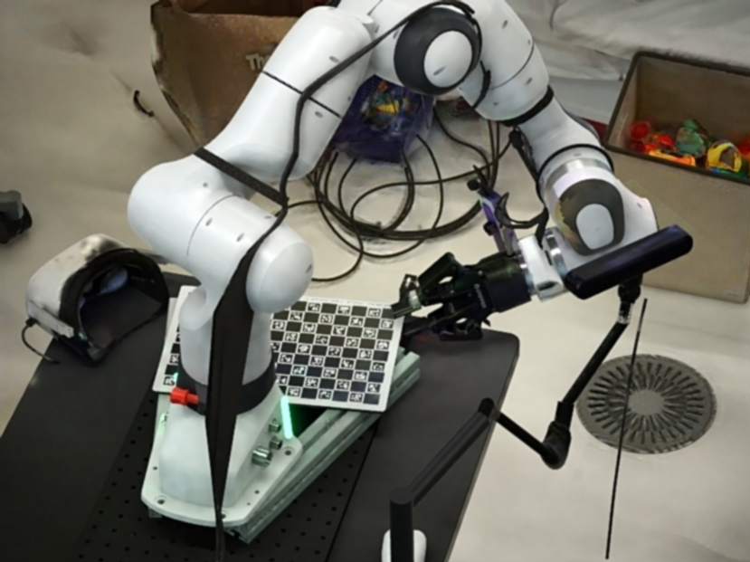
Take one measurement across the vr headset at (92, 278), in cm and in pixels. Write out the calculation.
Actual size ~ 13.6 cm
Edges: (69, 247), (131, 330)
Size in pixels = sqrt((131 - 69)**2 + (330 - 247)**2) = 104 px
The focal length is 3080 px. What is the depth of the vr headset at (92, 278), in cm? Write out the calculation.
Depth = focal length * actual size / size in pixels = 3080 * 13.6 / 104 = 402.8 cm
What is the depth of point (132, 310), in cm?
410.7
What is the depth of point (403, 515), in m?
3.548
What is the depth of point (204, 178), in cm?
360.9
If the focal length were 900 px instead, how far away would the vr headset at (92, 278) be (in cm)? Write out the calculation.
Depth = focal length * actual size / size in pixels = 900 * 13.6 / 104 = 117.7 cm
